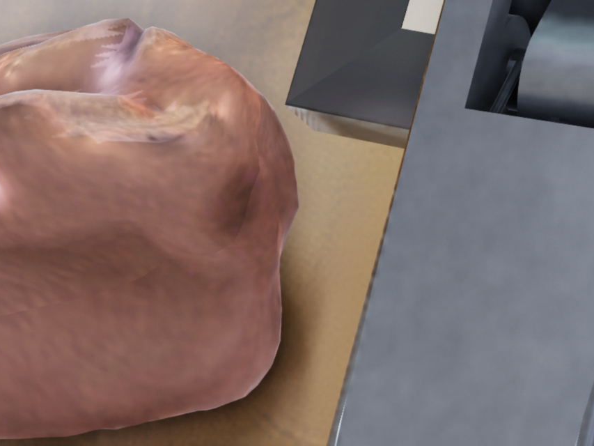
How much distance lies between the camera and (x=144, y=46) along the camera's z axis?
493mm

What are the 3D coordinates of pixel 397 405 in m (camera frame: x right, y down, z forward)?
(0.013, 0.024, 0.320)

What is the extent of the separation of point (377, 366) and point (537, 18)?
0.191 feet

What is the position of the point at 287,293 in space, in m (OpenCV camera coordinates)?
(-0.002, 0.015, 0.542)

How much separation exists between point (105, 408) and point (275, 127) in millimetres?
68

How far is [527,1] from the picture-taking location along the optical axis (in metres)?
0.346

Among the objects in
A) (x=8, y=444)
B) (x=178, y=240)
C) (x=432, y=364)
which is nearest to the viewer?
(x=432, y=364)

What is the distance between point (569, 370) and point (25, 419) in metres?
0.213

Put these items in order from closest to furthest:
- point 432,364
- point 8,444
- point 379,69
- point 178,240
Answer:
point 432,364, point 379,69, point 178,240, point 8,444

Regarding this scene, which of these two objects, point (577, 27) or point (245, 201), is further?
point (245, 201)

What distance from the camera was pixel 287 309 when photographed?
0.541 m

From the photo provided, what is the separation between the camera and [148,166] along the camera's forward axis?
0.474 m

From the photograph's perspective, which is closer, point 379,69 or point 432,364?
point 432,364

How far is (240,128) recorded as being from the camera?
0.487 meters

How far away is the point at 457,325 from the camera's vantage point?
0.321m

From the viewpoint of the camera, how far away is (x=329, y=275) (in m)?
0.543

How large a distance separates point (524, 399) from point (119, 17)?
0.258 metres

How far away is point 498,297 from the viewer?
1.051ft

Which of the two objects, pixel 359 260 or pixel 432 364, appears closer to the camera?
pixel 432 364

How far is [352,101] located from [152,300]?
0.398 feet

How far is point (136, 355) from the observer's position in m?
0.505

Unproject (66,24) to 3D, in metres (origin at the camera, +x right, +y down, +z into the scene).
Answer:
(-0.051, -0.044, 0.553)
